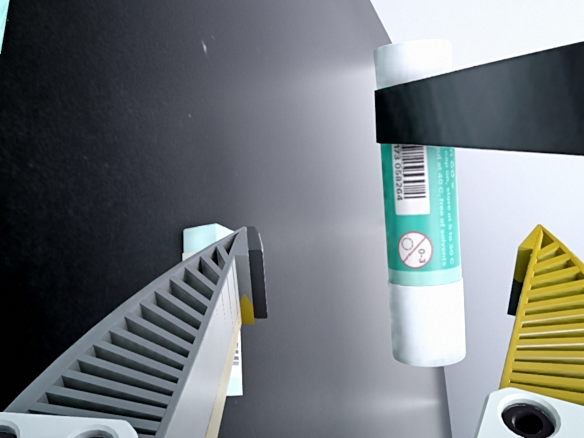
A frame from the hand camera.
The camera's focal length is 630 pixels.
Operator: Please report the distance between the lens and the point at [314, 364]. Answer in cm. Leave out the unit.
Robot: 32.8
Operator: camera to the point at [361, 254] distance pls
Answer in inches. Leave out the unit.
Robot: 17.4
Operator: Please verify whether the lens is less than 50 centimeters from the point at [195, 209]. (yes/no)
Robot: Yes.
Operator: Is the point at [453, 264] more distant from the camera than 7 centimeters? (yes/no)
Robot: Yes.
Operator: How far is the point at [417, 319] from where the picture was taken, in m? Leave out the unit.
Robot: 0.160
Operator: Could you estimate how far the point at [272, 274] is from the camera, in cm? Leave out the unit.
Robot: 29.8
